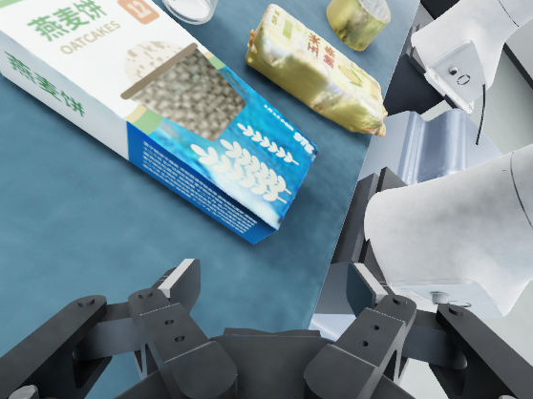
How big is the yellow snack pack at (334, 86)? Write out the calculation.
Real size ~ 17.9 cm
Edge pixels: (256, 30), (383, 121)
Size in the image = sqrt((383 - 256)**2 + (121 - 30)**2) = 156 px
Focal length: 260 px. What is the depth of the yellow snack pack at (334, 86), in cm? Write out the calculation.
Depth = focal length * real size / size in the image = 260 * 17.9 / 156 = 29.8 cm
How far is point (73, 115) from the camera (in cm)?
18.0
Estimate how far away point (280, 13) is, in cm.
27.4
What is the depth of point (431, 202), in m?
0.261
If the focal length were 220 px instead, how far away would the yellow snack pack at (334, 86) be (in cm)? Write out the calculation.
Depth = focal length * real size / size in the image = 220 * 17.9 / 156 = 25.2 cm
